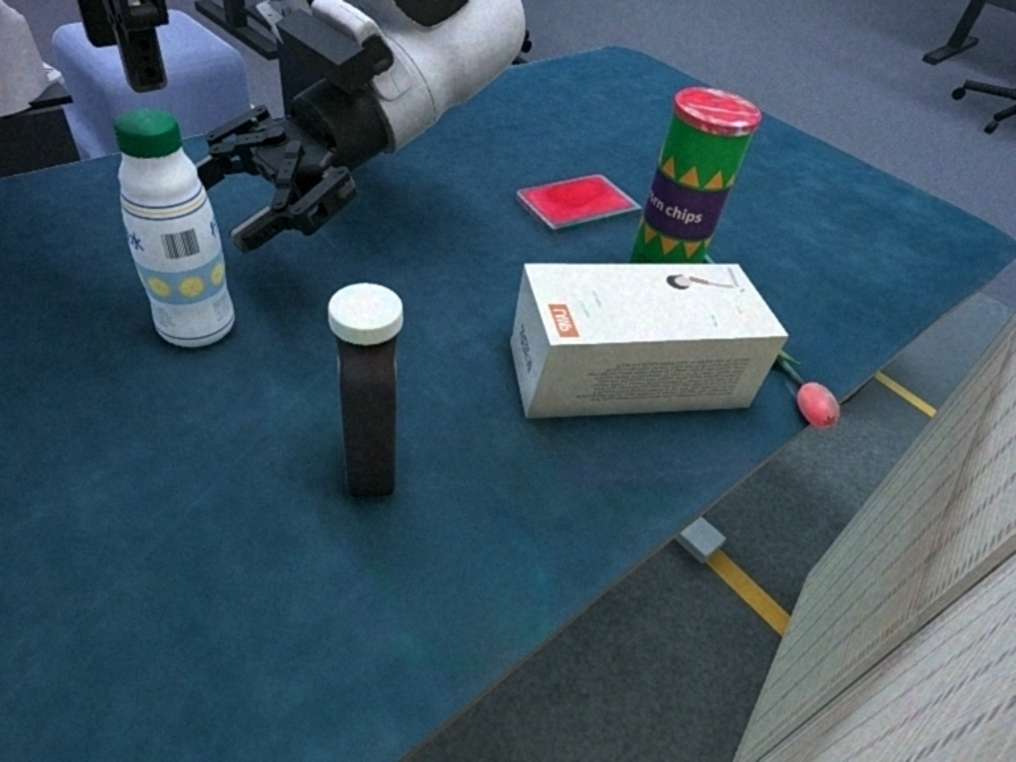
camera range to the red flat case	83 cm
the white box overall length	23 cm
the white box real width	13 cm
